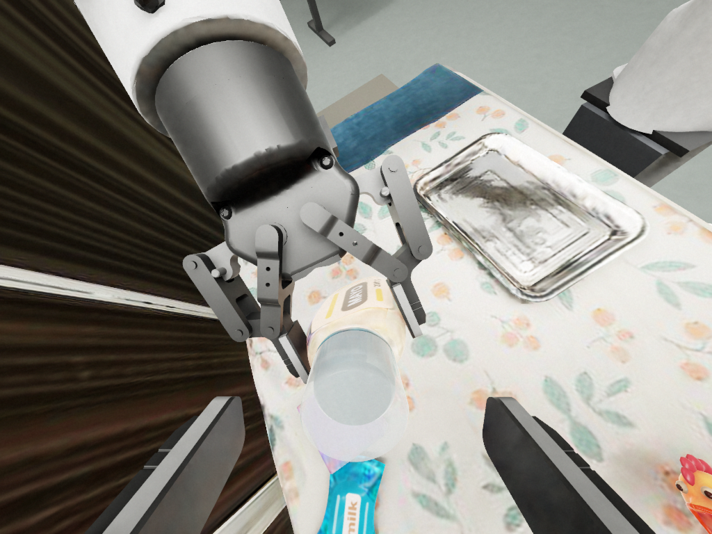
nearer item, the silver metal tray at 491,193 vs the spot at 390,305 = the spot at 390,305
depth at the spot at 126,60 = 8.2 cm
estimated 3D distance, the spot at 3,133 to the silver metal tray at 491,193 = 79.4 cm
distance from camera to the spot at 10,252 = 36.9 cm
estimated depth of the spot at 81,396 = 33.5 cm
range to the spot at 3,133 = 34.8 cm
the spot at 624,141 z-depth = 33.2 cm
